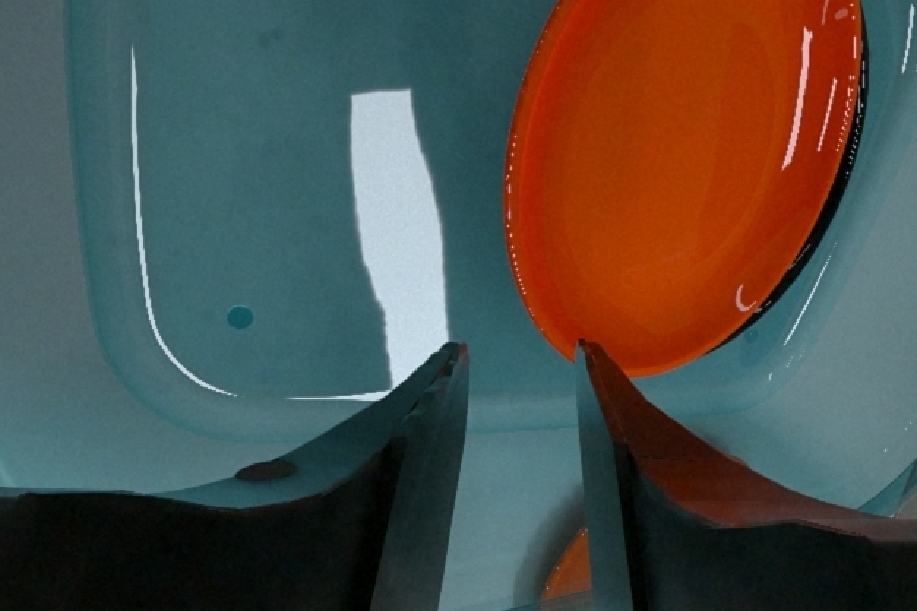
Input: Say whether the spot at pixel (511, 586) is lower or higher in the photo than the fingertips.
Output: The spot at pixel (511, 586) is lower in the photo.
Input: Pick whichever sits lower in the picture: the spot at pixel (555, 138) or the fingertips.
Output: In the picture, the fingertips appear lower than the spot at pixel (555, 138).
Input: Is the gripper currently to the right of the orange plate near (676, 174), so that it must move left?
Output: nope
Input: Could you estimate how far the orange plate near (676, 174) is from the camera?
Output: Relative to the camera, the orange plate near (676, 174) sits at a depth of 7.7 in.
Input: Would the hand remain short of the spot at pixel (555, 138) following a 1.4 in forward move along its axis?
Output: yep
